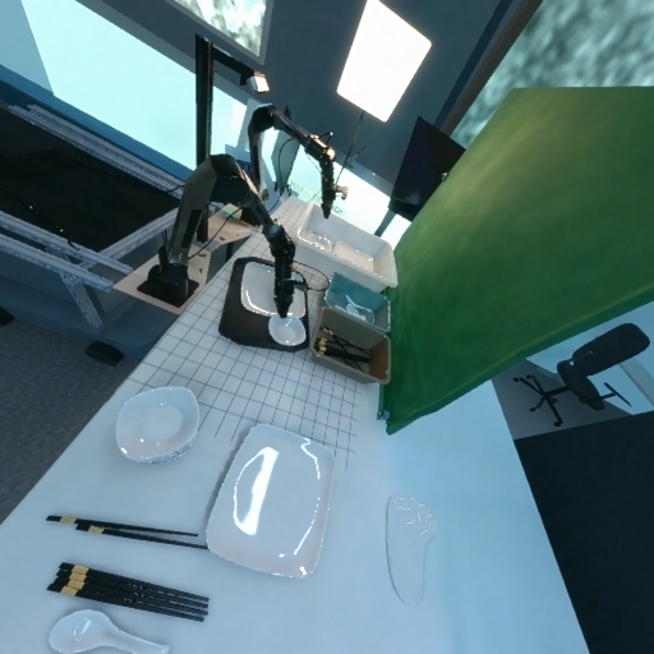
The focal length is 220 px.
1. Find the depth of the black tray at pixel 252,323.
76.3 centimetres
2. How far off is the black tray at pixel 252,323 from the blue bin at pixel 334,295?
41.6 centimetres
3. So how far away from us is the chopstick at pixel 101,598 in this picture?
35.2 centimetres
